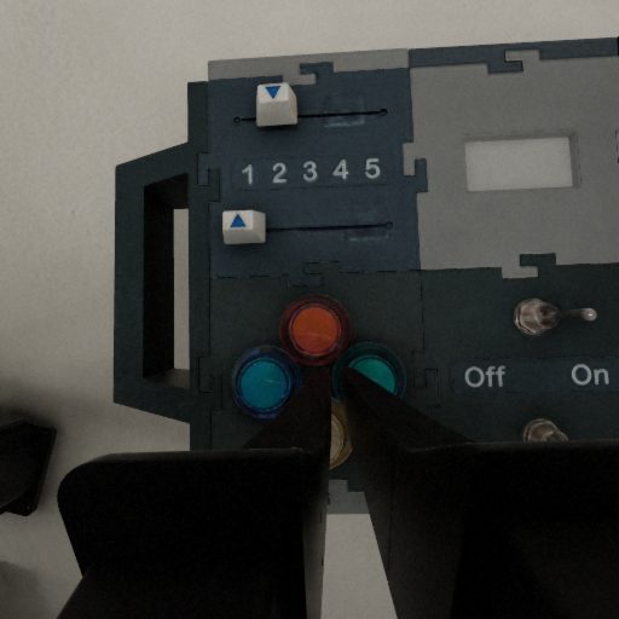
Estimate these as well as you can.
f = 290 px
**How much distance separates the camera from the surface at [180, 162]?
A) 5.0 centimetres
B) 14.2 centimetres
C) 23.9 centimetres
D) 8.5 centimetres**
B) 14.2 centimetres

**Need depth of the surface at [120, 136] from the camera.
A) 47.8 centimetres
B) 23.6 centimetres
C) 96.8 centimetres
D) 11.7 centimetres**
B) 23.6 centimetres

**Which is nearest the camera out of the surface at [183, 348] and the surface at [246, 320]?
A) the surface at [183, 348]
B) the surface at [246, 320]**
B) the surface at [246, 320]

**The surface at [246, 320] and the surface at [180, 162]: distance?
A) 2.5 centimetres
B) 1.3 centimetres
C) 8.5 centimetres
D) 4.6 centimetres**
C) 8.5 centimetres

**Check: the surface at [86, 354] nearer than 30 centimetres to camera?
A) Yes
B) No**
A) Yes

